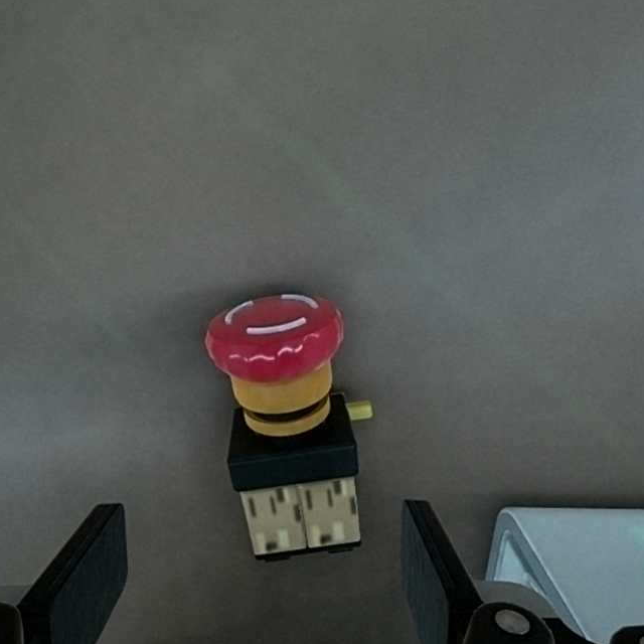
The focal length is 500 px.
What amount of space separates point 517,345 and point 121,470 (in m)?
0.148

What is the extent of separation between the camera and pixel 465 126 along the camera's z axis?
0.150m

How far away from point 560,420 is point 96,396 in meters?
0.165

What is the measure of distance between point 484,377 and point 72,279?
14.1cm

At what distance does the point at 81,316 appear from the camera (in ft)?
0.528

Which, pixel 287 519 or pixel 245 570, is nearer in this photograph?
pixel 287 519

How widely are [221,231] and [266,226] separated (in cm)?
1.4

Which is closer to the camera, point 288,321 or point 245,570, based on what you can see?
point 288,321

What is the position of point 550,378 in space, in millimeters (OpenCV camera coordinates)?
(79, 20, 177)

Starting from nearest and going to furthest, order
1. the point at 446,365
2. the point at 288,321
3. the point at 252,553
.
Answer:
the point at 288,321, the point at 446,365, the point at 252,553

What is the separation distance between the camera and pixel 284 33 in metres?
0.139

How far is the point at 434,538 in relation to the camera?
102 millimetres

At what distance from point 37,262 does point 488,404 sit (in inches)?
6.23

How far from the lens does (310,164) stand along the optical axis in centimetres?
15.0

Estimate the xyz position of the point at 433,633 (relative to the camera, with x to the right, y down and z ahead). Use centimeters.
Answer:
(2.1, 5.9, 9.4)

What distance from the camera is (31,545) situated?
0.189 meters

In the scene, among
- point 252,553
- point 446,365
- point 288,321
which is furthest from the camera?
point 252,553

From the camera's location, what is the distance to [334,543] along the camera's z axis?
0.159 m

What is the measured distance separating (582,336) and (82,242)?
166 mm

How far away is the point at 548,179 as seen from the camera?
0.156 metres

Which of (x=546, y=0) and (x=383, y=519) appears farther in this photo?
(x=383, y=519)

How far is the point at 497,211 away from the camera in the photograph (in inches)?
6.22

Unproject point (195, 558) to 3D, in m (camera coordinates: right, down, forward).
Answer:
(-0.051, 0.095, 0.194)
